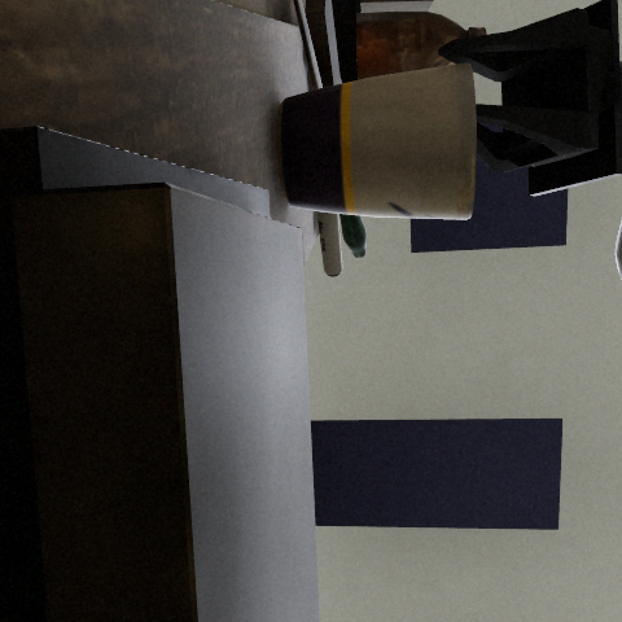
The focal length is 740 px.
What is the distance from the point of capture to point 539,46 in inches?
16.30

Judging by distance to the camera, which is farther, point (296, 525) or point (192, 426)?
point (296, 525)

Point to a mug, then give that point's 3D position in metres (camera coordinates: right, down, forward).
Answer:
(377, 123), at (0.035, -0.097, 0.389)

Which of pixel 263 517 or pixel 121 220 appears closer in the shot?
pixel 121 220

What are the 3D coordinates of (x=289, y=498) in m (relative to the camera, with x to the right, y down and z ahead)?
(-0.005, 0.046, 0.182)

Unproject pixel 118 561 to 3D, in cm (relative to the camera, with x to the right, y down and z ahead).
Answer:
(-2.0, 2.6, 7.5)

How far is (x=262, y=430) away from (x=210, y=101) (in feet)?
0.580

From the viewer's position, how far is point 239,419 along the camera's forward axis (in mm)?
108

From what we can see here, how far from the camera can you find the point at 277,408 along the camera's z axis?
0.163 meters

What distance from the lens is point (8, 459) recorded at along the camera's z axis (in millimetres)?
116

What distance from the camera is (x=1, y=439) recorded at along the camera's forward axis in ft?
0.380

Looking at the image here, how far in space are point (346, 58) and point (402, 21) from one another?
65 mm

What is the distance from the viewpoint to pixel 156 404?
7.4 cm

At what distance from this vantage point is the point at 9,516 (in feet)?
0.385

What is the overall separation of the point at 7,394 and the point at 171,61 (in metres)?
0.149

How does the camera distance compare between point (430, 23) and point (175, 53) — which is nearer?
point (175, 53)

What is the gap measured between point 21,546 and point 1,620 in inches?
0.54

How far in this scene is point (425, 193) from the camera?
399 millimetres
